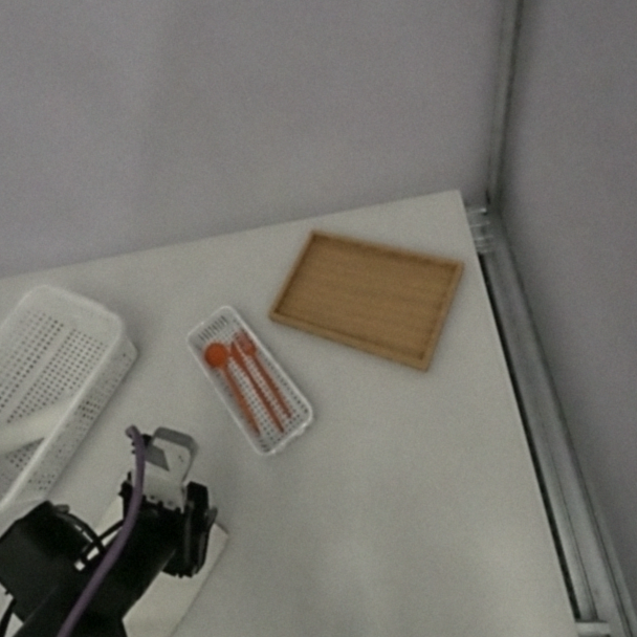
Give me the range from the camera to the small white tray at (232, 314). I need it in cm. 81.9 centimetres.
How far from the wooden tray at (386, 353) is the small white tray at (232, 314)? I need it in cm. 28.8 centimetres.
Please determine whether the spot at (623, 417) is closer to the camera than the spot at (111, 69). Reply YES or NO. YES.
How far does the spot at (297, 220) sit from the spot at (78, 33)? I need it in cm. 47.2 centimetres.
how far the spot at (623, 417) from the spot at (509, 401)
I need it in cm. 16.4 centimetres.
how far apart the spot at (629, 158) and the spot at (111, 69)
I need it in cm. 62.5 centimetres.
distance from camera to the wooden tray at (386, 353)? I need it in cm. 70.8 centimetres.
